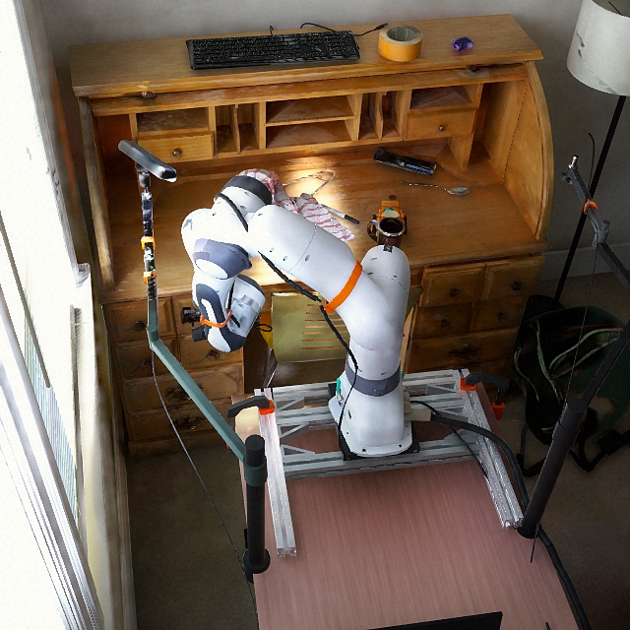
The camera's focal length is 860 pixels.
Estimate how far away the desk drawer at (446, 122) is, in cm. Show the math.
True size ≈ 21.6 cm
Edges: (404, 127), (476, 120)
Size in pixels = √((476 − 404)² + (127 − 120)²) = 72 px
Distance from the camera = focal length × true size ÷ size in pixels = 860 × 21.6 ÷ 72 = 258.0 cm
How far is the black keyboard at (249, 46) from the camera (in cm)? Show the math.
True size ≈ 44.7 cm
Edges: (188, 50), (355, 40)
Size in pixels = √((355 − 188)² + (50 − 40)²) = 167 px
Distance from the camera = focal length × true size ÷ size in pixels = 860 × 44.7 ÷ 167 = 230.2 cm
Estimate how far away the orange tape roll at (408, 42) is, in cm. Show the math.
True size ≈ 11.5 cm
Edges: (379, 40), (422, 45)
Size in pixels = √((422 − 379)² + (45 − 40)²) = 43 px
Distance from the camera = focal length × true size ÷ size in pixels = 860 × 11.5 ÷ 43 = 230.0 cm
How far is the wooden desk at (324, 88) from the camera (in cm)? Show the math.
True size ≈ 117.6 cm
Edges: (91, 108), (526, 71)
Size in pixels = √((526 − 91)² + (108 − 71)²) = 437 px
Distance from the camera = focal length × true size ÷ size in pixels = 860 × 117.6 ÷ 437 = 231.4 cm
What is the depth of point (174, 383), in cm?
252.8
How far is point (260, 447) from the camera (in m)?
1.450
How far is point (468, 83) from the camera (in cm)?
236.1
